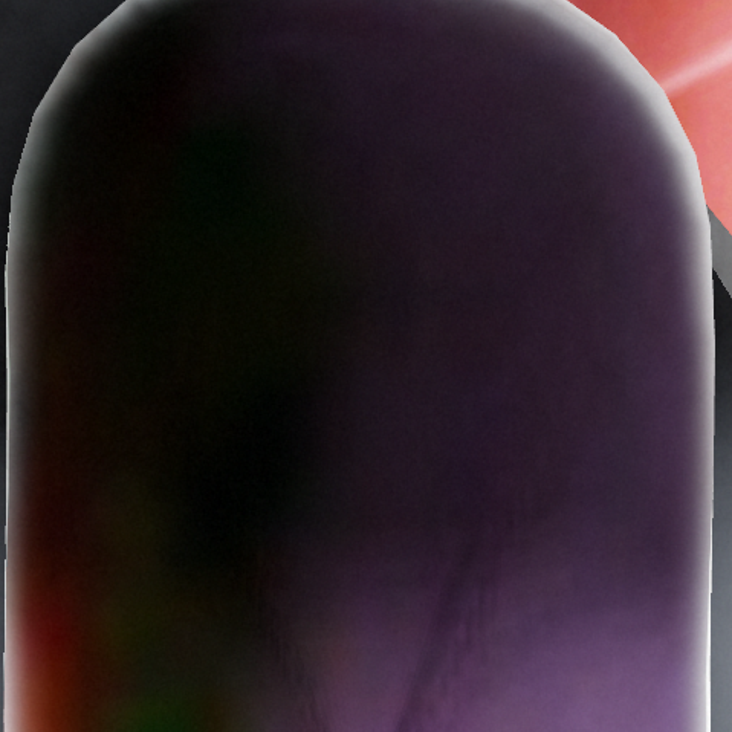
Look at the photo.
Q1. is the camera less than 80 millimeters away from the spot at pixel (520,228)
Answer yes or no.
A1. No.

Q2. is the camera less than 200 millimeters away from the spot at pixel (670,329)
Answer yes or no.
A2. Yes.

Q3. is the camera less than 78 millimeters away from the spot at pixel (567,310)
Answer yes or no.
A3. No.

